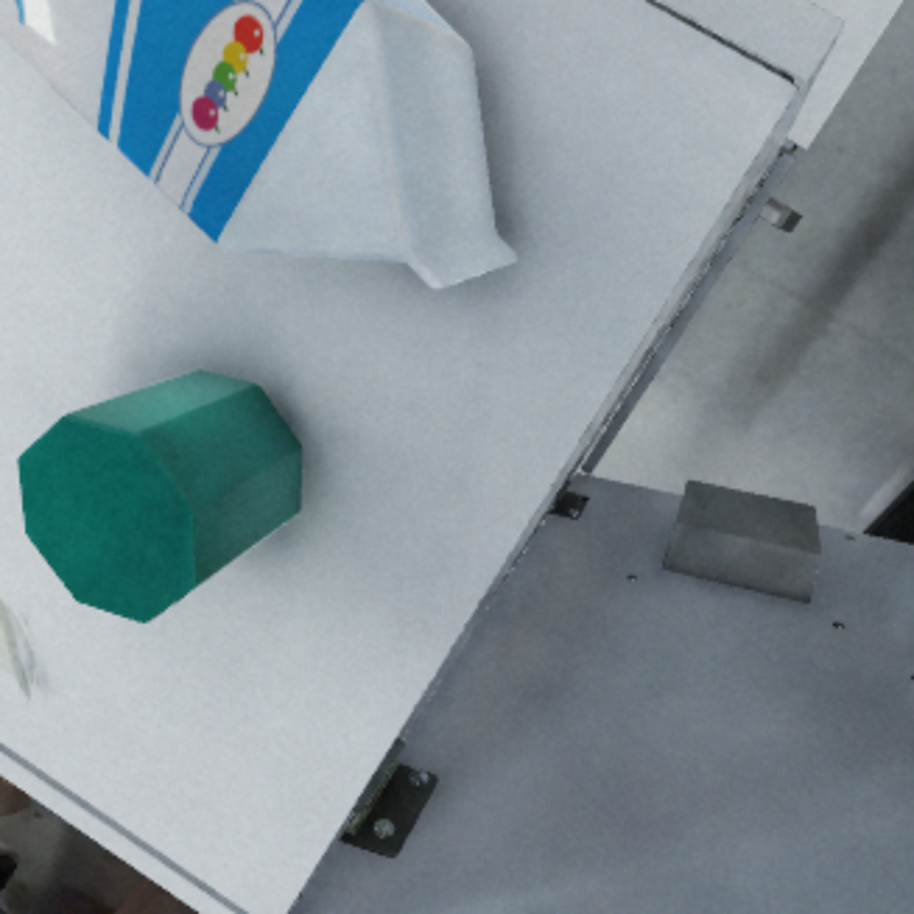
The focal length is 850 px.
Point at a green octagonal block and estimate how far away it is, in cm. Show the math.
Pixel: (124, 524)
Endpoints: (47, 562), (270, 400)
Size in pixels = √((270 - 47)² + (562 - 400)²) = 276 px
Actual size ≈ 5.2 cm
Distance = focal length × actual size / size in pixels = 850 × 5.2 / 276 = 16.0 cm
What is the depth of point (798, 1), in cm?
12.1
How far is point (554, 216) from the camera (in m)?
0.145
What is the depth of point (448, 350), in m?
0.160
